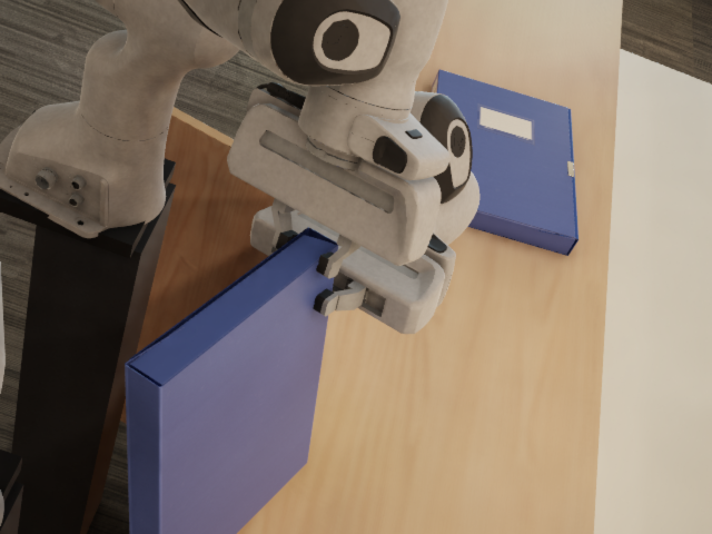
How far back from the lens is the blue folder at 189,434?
0.90 meters.
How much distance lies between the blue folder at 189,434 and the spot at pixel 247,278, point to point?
0.14 meters.
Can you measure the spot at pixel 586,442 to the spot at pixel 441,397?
0.20 meters.
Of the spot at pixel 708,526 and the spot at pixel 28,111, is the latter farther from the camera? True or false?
True.
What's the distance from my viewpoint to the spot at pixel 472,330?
1.46 meters.
